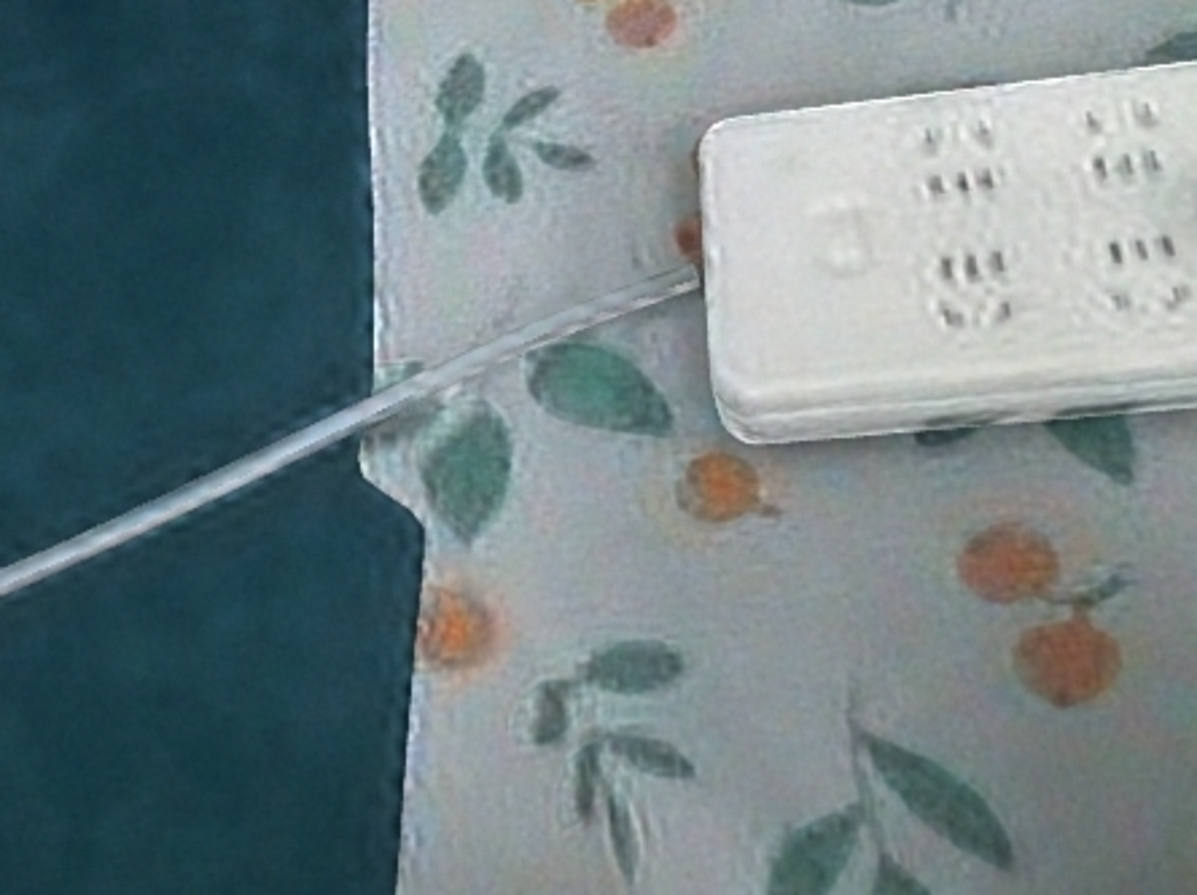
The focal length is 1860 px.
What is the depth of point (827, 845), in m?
0.448
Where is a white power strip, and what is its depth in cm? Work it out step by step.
Pixel: (958, 240)
Opposite edges: (1016, 83), (1044, 418)
Size in pixels = sqrt((1044 - 1016)^2 + (418 - 83)^2) = 336 px
Physical size: about 9.1 cm
Distance from the camera = focal length * physical size / size in pixels = 1860 * 9.1 / 336 = 50.4 cm
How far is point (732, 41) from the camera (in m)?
0.557
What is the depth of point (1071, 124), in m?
0.488
